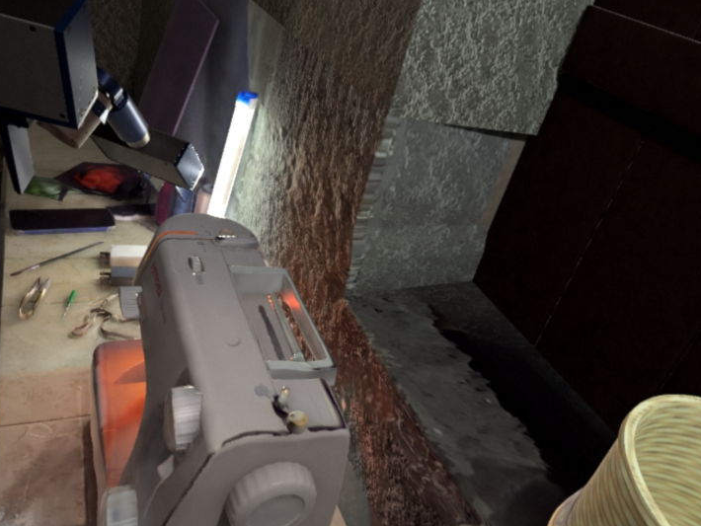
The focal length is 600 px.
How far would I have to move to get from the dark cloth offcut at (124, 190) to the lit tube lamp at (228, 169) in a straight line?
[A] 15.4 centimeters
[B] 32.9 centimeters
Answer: [B]
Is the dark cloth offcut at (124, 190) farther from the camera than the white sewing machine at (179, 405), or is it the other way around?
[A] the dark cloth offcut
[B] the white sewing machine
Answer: [A]
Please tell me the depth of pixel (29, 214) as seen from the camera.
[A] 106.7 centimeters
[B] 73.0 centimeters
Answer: [A]
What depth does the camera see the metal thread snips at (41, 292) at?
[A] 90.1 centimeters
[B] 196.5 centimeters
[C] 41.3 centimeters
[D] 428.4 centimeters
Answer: [A]
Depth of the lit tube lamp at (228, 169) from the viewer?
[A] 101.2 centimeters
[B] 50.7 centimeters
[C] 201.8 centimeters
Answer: [A]
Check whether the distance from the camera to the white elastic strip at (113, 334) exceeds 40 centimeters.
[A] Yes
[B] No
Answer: [A]
